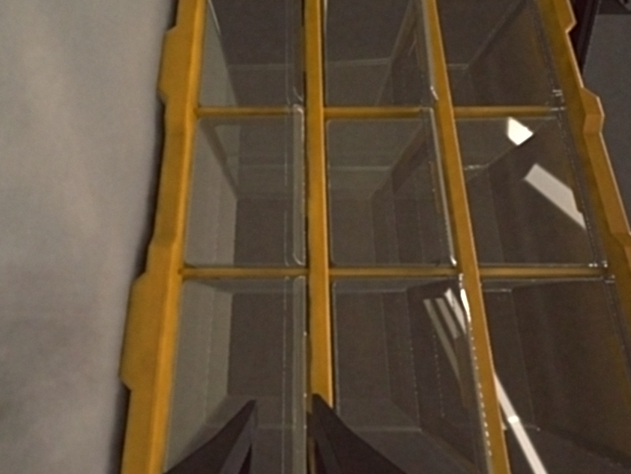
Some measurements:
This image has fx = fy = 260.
How far into the scene is point x=162, y=418, counting from the camera?
approx. 12.7 centimetres
What's the z-distance of point x=310, y=13 from the camera?
approx. 21.9 centimetres
camera to point x=10, y=94 distance pls
approx. 8.1 centimetres
Could you work out the distance between point x=10, y=94 and point x=68, y=367?
approx. 10.6 centimetres
What is the range offset of point x=156, y=170 behind point x=112, y=454?
approx. 5.8 centimetres
Which one is less deep in the scene, point x=137, y=247 or point x=68, y=367?
point x=68, y=367
Calculate the distance from point x=156, y=170 to point x=310, y=13.
approx. 17.4 centimetres
